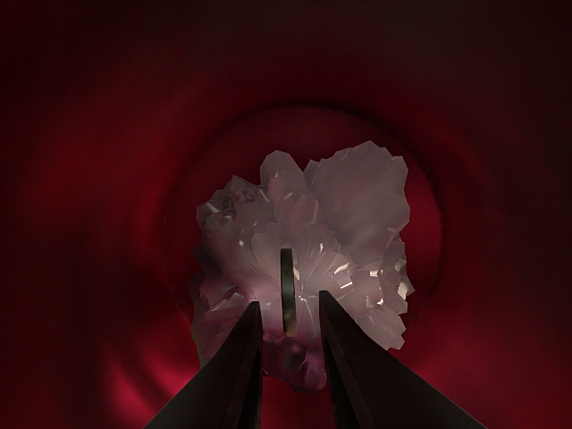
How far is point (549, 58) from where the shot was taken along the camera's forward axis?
0.066 m

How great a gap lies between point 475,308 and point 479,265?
21 mm

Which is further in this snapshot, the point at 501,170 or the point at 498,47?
the point at 501,170

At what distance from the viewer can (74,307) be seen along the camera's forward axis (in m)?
0.122

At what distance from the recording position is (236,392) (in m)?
0.067

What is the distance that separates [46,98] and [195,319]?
13.3 cm

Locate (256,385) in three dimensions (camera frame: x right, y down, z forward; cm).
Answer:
(-0.9, 5.2, 9.6)

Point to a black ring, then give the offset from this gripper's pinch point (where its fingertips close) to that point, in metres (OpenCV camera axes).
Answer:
(289, 260), offset (0.000, -0.016, 0.007)

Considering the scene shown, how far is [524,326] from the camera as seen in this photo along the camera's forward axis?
124mm

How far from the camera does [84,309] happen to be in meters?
0.127

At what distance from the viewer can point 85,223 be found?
0.388 ft

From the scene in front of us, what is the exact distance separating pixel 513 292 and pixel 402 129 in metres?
0.087

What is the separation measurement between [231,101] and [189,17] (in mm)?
76

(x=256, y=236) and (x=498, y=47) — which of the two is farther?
(x=256, y=236)

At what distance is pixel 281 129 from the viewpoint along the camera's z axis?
175 millimetres

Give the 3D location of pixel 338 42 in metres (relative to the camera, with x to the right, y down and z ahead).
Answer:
(0.016, -0.052, 0.097)

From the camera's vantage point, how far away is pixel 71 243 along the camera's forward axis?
115mm

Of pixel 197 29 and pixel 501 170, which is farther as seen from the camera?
pixel 501 170
